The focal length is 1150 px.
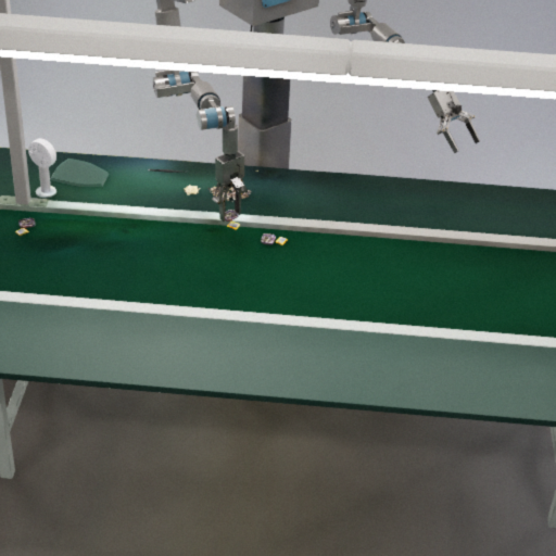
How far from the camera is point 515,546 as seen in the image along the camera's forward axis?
366.4 cm

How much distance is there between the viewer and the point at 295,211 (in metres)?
3.750

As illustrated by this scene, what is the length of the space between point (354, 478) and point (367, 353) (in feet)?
2.628

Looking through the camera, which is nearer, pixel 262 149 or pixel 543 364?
pixel 543 364

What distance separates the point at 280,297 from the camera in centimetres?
342.4

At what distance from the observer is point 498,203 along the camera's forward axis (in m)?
3.836

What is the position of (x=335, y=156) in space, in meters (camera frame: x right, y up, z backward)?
(0.271, 0.576, -5.477)

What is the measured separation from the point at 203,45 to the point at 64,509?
1.891 meters

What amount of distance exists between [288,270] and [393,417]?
86.3 cm

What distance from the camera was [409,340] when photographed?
128.47 inches

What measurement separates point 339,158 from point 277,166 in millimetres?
1466

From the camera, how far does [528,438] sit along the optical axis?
13.286 ft

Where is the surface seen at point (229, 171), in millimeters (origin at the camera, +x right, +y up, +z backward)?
(-146, 323, -3477)

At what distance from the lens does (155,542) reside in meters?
3.617

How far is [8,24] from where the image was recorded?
2391 millimetres

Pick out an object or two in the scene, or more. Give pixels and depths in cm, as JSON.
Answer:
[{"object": "small white desk fan", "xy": [39, 156], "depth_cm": 367.1}, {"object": "white rail", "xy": [358, 229], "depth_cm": 368.2}, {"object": "flat translucent sheet", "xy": [95, 174], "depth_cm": 385.5}]

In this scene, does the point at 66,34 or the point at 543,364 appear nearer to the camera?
the point at 66,34

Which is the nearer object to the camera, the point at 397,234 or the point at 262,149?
the point at 397,234
